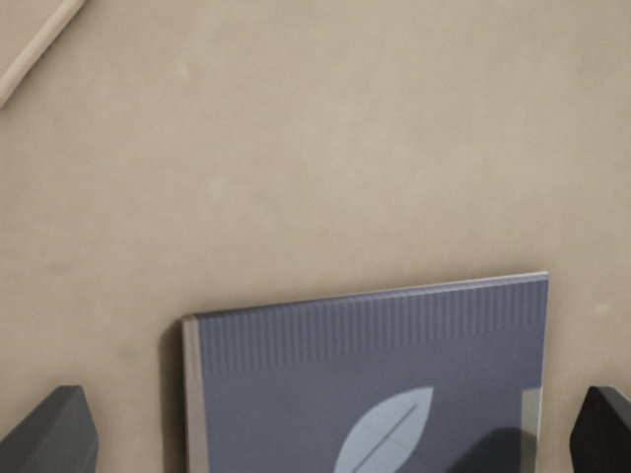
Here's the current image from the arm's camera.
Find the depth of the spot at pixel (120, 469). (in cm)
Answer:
Approximately 11.1 cm.
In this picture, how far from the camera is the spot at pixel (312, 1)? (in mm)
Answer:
Approximately 95 mm.
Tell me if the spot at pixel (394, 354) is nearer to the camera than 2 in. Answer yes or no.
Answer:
No.
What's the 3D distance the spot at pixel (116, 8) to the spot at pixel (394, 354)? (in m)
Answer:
Approximately 0.064 m.
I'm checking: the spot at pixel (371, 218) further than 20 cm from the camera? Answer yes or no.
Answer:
No.
